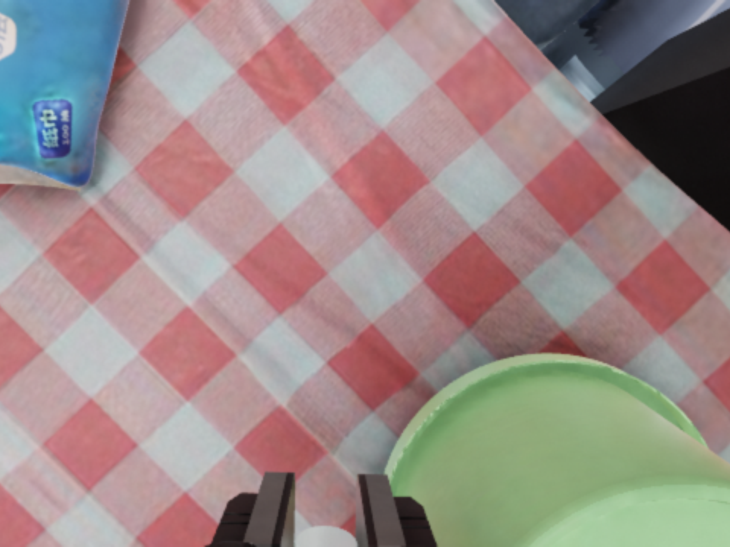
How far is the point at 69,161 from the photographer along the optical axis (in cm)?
26.9

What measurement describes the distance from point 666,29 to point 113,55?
1.880 feet

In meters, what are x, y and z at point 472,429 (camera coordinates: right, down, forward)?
(0.042, 0.061, 0.265)

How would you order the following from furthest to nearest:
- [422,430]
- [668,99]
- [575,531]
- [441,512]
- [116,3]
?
[668,99] > [422,430] > [116,3] > [441,512] > [575,531]

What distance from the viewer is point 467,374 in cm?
29.6

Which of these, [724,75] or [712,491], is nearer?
[712,491]

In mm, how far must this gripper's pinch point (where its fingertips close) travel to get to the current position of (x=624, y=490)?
92

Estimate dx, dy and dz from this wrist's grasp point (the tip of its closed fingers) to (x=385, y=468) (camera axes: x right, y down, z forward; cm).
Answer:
(1.8, 3.1, 15.2)

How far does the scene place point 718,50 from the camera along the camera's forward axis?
1.434ft

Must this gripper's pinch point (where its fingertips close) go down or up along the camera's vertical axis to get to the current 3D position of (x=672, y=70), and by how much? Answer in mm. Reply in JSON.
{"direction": "up", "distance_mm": 200}

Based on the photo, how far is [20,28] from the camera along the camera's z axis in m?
0.247

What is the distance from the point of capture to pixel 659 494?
19.0 cm

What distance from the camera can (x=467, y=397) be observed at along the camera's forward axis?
0.293 m

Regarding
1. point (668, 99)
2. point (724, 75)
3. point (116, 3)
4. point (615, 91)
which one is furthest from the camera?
point (615, 91)

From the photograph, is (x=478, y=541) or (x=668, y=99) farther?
(x=668, y=99)

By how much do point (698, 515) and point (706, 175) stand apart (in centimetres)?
34.1

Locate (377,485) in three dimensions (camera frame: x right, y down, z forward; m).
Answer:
(0.003, 0.045, 0.144)

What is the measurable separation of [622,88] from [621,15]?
122mm

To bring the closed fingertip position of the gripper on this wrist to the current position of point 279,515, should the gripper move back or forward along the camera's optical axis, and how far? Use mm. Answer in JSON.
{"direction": "back", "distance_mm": 20}

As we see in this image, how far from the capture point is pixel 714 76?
394mm

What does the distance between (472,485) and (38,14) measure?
0.236 m

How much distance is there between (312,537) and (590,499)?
88mm

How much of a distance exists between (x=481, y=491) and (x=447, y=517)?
0.017 metres

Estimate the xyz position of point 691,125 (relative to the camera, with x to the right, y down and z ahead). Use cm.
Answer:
(21.0, -9.6, 44.6)

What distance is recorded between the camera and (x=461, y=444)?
0.856 ft

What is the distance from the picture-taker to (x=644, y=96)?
0.479 meters

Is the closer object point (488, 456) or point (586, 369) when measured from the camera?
point (488, 456)
